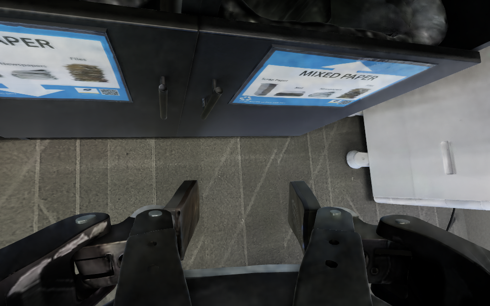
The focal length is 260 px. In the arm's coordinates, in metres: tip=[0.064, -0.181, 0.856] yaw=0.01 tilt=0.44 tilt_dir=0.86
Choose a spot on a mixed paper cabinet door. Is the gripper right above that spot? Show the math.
Mixed paper cabinet door: at (245, 94)
Spot straight below the gripper: (175, 190)
Gap right in the picture ≈ 0.101 m
Gap up in the picture ≈ 0.182 m
Picture right, in the arm's axes = (cos(yaw), sin(yaw)) = (cos(0.01), sin(0.01)) = (1.000, 0.010)
Picture up, in the arm's axes = (-sin(yaw), cos(yaw)) = (-0.010, 1.000)
Move = gap right × picture right + gap up × picture up = 0.101 × (1.000, 0.010) + 0.182 × (-0.010, 1.000) = (0.099, 0.183) m
Goal = tip + move = (0.064, -0.181) + (0.099, 0.183) = (0.163, 0.002) m
Distance to move = √(0.099² + 0.183²) = 0.208 m
Lined up (within 0.02 m)? 0.208 ≥ 0.02, so no
